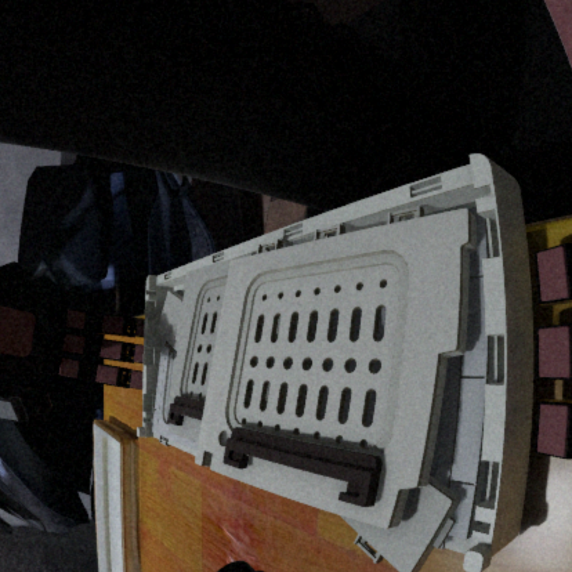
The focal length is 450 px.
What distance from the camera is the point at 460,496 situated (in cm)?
21.0

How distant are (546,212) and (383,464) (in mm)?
350

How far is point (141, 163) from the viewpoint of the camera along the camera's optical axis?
0.992ft

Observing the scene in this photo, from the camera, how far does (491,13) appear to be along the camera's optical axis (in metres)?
0.472

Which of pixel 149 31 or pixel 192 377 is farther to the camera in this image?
pixel 192 377

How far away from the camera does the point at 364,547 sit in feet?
0.795

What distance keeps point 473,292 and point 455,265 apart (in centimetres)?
1.9

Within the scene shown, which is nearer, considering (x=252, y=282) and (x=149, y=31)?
(x=149, y=31)

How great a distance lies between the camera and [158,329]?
0.552m

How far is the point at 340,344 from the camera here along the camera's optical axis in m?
0.278

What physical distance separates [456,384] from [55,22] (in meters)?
0.293

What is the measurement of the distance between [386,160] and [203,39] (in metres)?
0.182

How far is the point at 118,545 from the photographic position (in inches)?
28.32

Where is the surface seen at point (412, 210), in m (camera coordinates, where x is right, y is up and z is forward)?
(0.080, 0.048, 0.272)

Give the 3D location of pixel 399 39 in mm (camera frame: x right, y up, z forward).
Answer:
(182, 375, 598)

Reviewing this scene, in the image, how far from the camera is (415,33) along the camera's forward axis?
0.574m

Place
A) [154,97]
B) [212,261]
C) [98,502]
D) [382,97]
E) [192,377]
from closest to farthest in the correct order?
1. [154,97]
2. [382,97]
3. [192,377]
4. [212,261]
5. [98,502]
